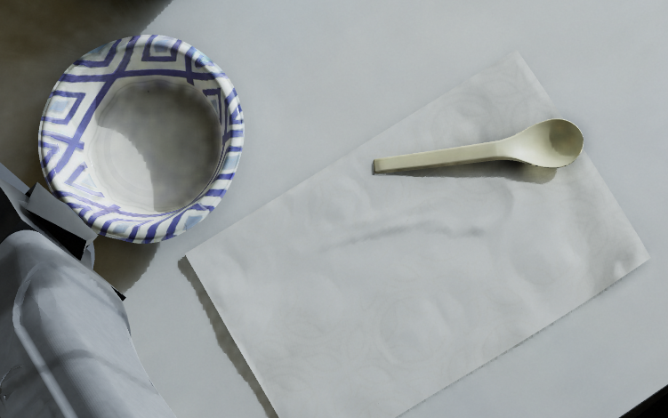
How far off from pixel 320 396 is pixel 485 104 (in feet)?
0.785

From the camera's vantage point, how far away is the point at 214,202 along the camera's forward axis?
80.6 centimetres

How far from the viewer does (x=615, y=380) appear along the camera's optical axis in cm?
78.1

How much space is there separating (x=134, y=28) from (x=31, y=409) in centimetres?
55.5

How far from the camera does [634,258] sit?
0.790 meters

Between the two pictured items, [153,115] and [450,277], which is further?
[153,115]

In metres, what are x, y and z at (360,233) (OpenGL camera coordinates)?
(0.019, -0.017, -0.821)

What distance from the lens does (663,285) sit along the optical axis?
789 mm

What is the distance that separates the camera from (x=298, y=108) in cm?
84.7

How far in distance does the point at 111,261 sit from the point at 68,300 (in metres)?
0.439

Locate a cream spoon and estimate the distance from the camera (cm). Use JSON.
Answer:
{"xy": [559, 146], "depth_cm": 81.2}

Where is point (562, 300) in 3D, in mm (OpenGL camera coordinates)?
(159, -64, -793)

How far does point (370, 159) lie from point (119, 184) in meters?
0.186

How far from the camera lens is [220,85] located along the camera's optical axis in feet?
2.690

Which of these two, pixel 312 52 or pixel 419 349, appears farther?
pixel 312 52

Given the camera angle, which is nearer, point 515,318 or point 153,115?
point 515,318

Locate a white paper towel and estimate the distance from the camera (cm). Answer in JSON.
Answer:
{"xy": [300, 294], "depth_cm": 81.9}

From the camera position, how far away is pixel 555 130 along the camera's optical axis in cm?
81.2

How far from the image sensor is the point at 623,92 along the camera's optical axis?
2.682 feet
